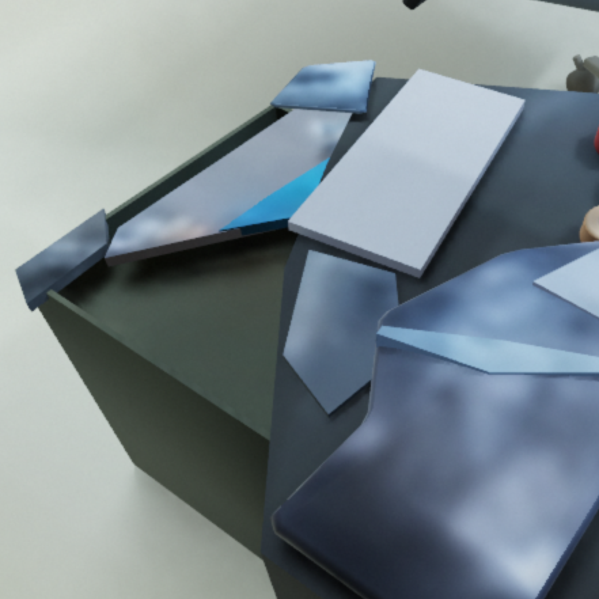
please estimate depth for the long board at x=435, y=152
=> 452 mm
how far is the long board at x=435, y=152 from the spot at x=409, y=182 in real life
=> 30 mm
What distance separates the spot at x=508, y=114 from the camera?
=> 468 mm
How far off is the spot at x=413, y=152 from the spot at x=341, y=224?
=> 73 mm
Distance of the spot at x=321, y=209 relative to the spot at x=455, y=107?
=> 122 mm
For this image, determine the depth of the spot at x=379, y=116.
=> 475 mm
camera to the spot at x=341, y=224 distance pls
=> 424 mm
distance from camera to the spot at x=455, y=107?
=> 475 mm
